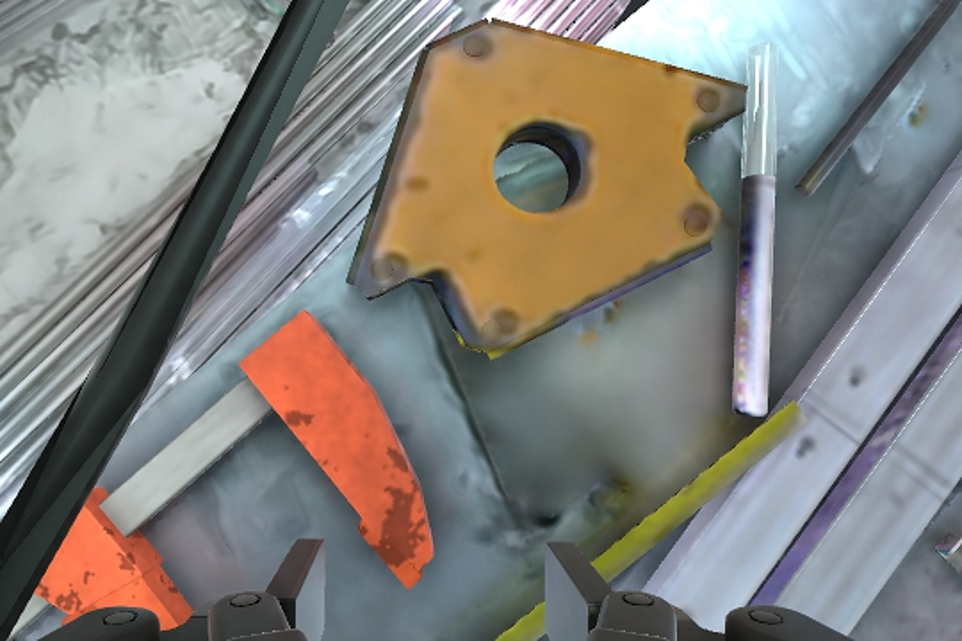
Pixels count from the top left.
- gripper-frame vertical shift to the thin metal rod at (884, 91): Up by 15 centimeters.
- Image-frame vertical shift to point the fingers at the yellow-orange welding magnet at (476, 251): Up.
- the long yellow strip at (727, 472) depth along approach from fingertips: 5 centimeters.
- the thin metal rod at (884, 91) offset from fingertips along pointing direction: 6 centimeters.
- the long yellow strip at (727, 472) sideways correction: Right by 10 centimeters.
